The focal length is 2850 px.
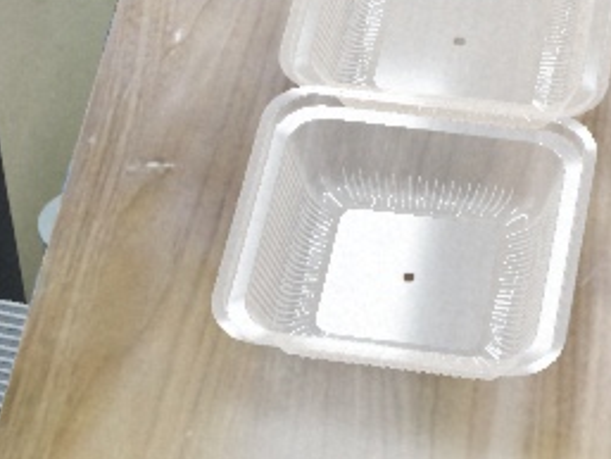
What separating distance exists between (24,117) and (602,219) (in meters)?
1.309

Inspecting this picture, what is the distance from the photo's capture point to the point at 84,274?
1.293 m

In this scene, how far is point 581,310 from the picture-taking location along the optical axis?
1.269 meters

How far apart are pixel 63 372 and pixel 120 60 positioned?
7.55 inches

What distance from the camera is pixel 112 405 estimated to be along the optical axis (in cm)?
124.3

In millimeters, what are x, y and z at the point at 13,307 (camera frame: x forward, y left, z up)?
(1940, 199, -54)

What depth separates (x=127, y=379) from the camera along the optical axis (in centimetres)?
125.3

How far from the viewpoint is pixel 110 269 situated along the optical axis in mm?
1294

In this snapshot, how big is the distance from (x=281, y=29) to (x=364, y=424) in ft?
0.801

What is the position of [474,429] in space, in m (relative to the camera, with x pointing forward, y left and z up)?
(1.228, -0.072, -0.086)

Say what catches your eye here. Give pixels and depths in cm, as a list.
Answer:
- clear clamshell container (383,82): 136.2 cm

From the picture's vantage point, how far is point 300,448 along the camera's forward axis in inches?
48.22

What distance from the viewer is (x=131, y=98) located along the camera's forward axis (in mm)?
1364

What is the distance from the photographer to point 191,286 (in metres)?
1.286
